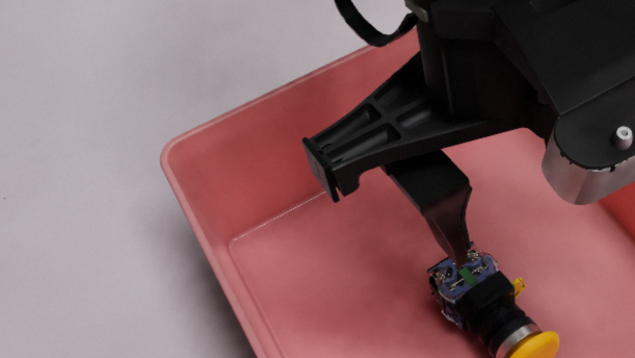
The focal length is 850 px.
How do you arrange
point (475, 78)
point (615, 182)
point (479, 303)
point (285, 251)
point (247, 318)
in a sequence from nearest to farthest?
1. point (615, 182)
2. point (475, 78)
3. point (247, 318)
4. point (479, 303)
5. point (285, 251)

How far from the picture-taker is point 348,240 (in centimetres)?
52.3

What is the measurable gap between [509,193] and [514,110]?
0.238 m

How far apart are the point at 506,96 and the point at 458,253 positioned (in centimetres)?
9.0

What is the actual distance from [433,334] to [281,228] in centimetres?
12.0

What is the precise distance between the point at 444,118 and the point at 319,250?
0.746 feet

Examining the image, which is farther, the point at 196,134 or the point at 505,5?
the point at 196,134

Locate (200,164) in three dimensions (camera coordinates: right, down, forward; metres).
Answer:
(-0.066, -0.008, 0.483)

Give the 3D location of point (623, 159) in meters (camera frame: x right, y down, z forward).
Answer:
(0.086, -0.005, 0.236)

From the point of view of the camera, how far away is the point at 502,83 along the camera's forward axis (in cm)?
28.6

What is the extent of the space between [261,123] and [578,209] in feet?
0.652

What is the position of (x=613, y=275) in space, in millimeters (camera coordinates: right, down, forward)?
(170, 55, 482)

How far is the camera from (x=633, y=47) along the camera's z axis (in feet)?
0.820

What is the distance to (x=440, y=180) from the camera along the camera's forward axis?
0.310 metres

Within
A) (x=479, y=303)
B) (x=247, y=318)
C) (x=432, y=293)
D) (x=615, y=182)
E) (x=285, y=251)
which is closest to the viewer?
(x=615, y=182)

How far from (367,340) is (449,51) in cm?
24.2

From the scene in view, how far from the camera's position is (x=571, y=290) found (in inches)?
18.91

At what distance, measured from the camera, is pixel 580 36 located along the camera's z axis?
9.95 inches

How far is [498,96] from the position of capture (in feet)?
0.951

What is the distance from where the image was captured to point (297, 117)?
49.2 centimetres

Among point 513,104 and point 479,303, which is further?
point 479,303

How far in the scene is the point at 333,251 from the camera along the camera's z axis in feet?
1.710
